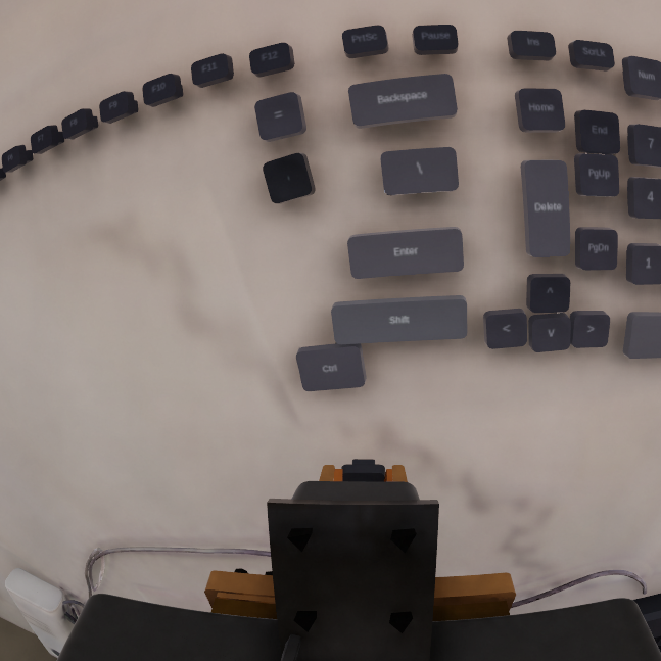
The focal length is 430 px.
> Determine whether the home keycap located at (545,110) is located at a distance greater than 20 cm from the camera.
no
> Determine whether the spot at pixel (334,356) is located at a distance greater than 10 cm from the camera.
yes
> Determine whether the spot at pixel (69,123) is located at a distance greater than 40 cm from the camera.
no
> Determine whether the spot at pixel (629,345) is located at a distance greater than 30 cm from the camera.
no
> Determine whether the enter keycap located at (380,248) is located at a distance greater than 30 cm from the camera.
no
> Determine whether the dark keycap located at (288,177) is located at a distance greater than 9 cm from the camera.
yes
